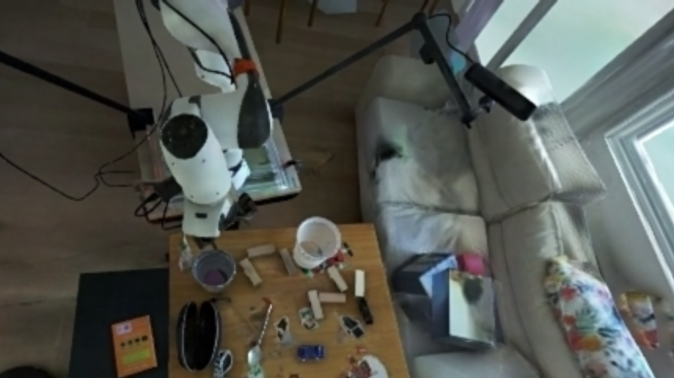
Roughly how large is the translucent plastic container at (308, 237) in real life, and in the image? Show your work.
Real size ≈ 12.8 cm
Edges: (317, 216), (317, 265)
Size in the image = 265 - 216 = 49 px
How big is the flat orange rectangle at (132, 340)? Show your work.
Real size ≈ 19.1 cm
Edges: (129, 320), (137, 371)
Size in the image = √((137 - 129)² + (371 - 320)²) = 52 px
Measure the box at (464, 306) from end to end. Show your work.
Real size ≈ 33.1 cm
Edges: (464, 271), (464, 346)
Size in the image = 346 - 271 = 75 px
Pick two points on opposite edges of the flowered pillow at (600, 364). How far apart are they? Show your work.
Real size ≈ 23.2 cm
Edges: (581, 374), (637, 346)
Size in the image = √((637 - 581)² + (374 - 346)²) = 63 px
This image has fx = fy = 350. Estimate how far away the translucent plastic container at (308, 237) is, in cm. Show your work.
Depth = focal length · real size / size in the image = 350 · 12.8 / 49 = 91.4 cm
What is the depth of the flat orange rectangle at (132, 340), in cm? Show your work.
Depth = focal length · real size / size in the image = 350 · 19.1 / 52 = 128.6 cm
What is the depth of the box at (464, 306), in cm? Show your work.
Depth = focal length · real size / size in the image = 350 · 33.1 / 75 = 154.5 cm
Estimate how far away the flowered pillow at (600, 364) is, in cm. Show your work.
Depth = focal length · real size / size in the image = 350 · 23.2 / 63 = 128.9 cm
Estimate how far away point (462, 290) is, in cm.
156.3
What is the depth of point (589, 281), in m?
1.477
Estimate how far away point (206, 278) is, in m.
0.878
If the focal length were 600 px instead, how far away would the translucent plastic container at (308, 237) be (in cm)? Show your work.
Depth = focal length · real size / size in the image = 600 · 12.8 / 49 = 156.7 cm
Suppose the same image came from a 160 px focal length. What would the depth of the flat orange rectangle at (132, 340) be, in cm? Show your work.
Depth = focal length · real size / size in the image = 160 · 19.1 / 52 = 58.8 cm
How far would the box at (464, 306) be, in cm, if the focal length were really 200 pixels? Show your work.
Depth = focal length · real size / size in the image = 200 · 33.1 / 75 = 88.3 cm
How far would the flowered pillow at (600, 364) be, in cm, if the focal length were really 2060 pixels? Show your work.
Depth = focal length · real size / size in the image = 2060 · 23.2 / 63 = 758.6 cm
